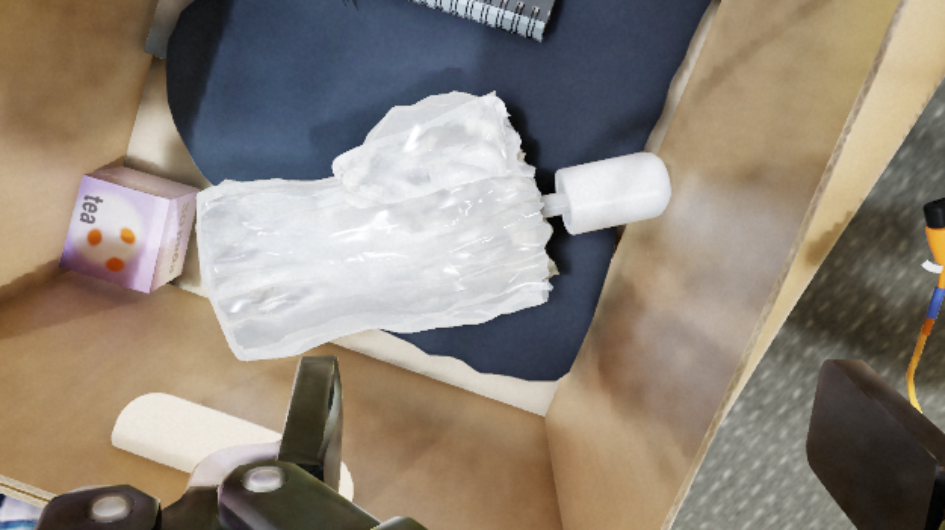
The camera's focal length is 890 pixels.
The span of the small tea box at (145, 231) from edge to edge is 7.2 centimeters.
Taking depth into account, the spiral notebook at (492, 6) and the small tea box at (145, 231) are 22.9 centimeters apart.
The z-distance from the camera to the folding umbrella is 44.9 centimeters.
